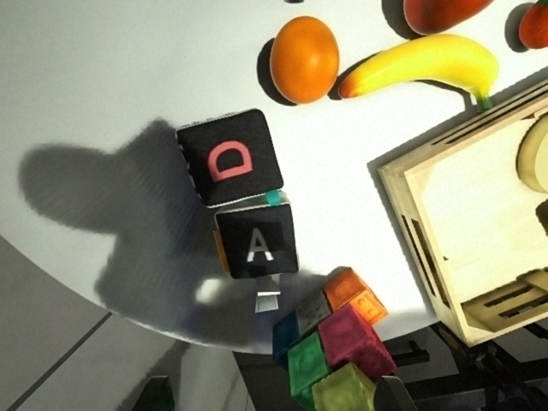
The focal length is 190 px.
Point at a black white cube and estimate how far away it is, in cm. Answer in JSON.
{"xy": [215, 149], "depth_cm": 16.6}
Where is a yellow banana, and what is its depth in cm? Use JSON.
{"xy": [411, 62], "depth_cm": 18.8}
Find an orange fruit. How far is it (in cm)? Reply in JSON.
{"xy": [301, 74], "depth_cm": 16.8}
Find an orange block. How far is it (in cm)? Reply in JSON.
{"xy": [366, 302], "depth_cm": 24.6}
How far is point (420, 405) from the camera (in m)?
0.325
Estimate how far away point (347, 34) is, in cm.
21.5
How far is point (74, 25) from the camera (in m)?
0.208
